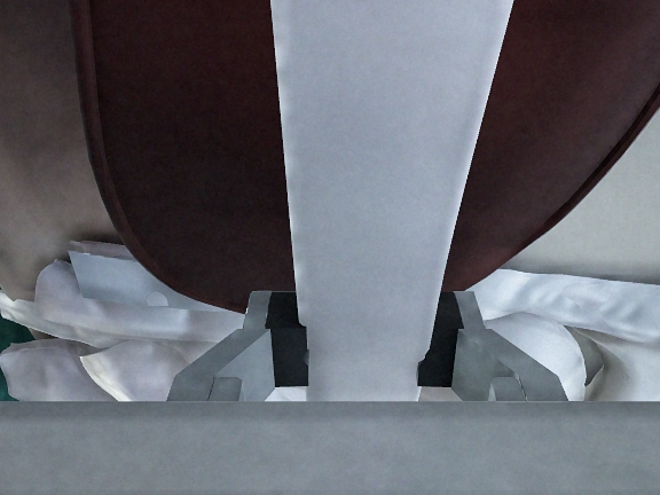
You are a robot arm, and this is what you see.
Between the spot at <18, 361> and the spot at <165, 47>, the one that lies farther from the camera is the spot at <18, 361>.
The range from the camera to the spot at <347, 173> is 9.7 centimeters.
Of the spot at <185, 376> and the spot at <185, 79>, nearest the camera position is the spot at <185, 376>.
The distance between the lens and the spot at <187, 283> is 24.3 centimeters.
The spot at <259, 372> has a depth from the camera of 14.0 centimeters.
